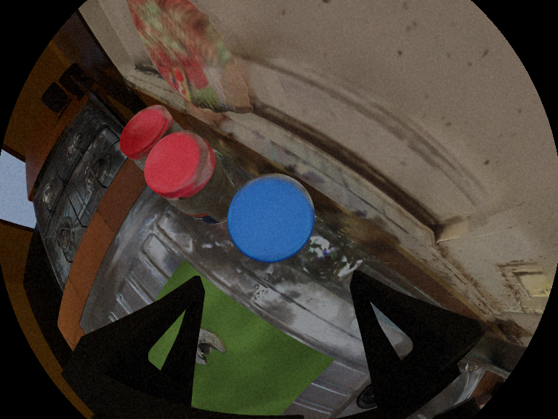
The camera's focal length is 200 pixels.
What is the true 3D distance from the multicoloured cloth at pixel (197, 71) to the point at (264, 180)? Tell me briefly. About 10.6 centimeters, straight-line.
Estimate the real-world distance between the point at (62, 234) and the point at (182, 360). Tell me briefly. Around 58.0 centimeters, point to point.
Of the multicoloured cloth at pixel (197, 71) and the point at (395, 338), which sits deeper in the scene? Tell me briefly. The point at (395, 338) is the more distant one.
